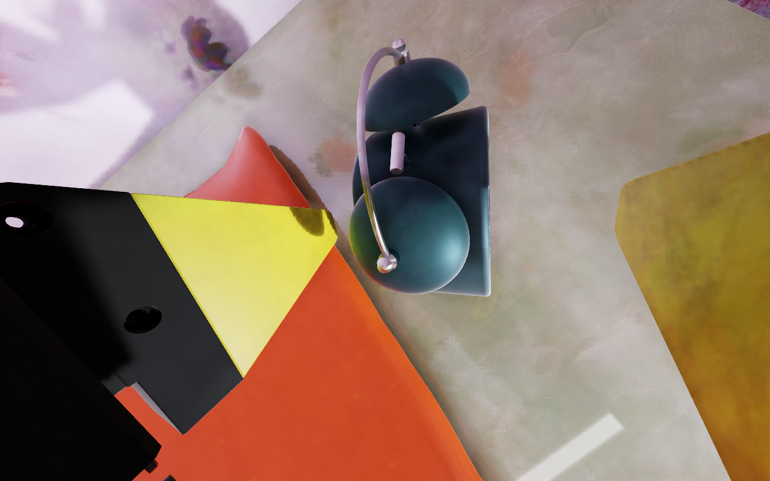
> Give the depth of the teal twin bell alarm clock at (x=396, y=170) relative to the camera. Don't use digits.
sixty-nine millimetres
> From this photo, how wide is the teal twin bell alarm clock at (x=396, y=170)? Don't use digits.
forty-seven millimetres
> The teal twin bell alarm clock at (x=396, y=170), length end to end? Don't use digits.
seventy-two millimetres
